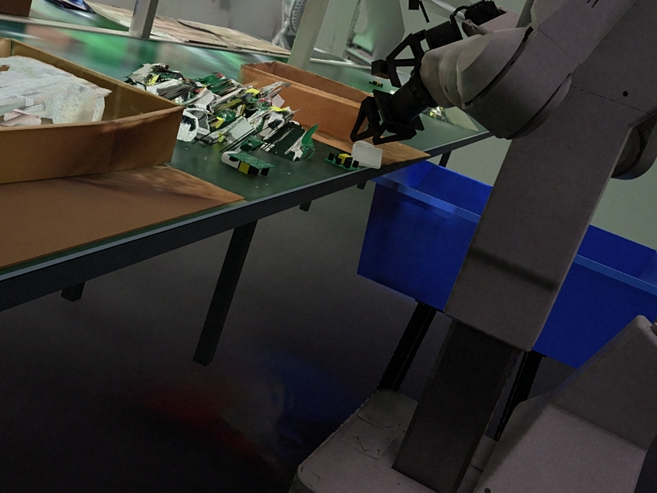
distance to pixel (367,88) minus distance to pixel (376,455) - 1.40 meters
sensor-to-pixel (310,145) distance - 1.26 meters
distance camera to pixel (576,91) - 1.22 meters
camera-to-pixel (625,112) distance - 1.20 meters
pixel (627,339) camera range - 1.29 meters
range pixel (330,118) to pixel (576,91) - 0.47 meters
